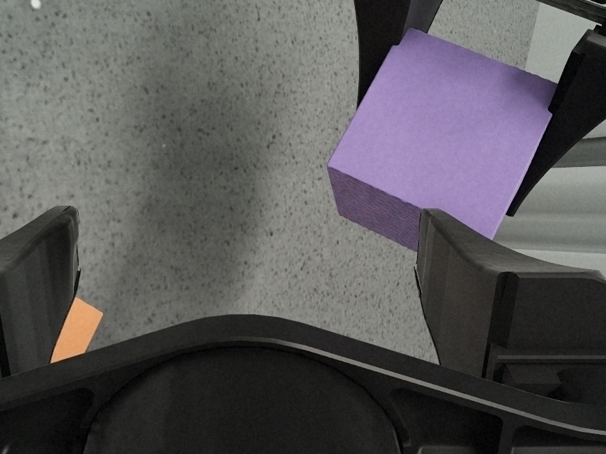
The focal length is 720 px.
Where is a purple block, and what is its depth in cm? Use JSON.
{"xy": [448, 110], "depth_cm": 25.1}
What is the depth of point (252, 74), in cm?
48.0
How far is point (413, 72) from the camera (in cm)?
25.8
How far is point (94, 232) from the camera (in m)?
0.39
